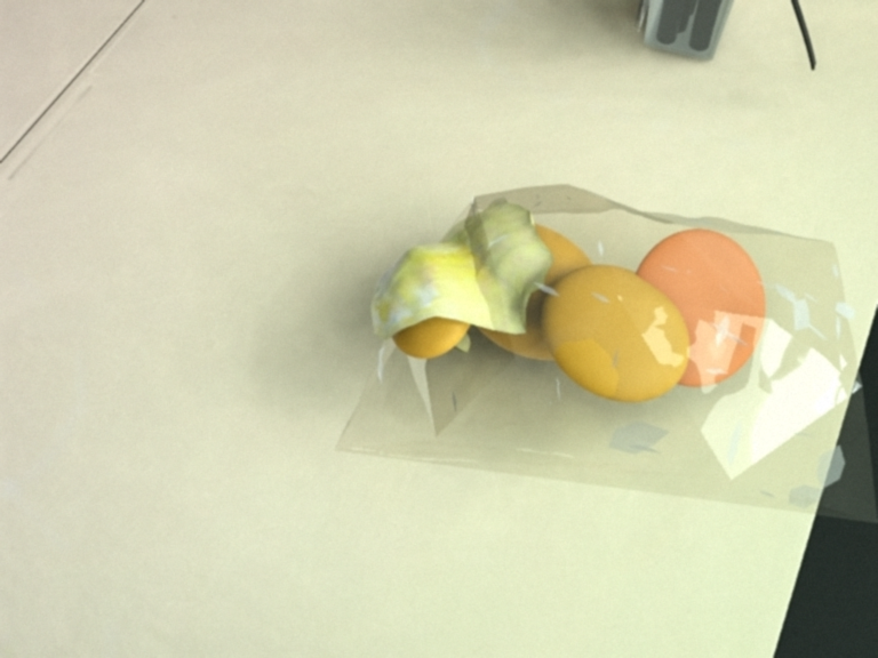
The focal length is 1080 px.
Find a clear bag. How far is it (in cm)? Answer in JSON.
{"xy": [740, 391], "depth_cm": 39.7}
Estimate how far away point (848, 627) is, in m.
1.21
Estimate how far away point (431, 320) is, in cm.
41.5
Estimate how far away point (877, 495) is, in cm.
129.4
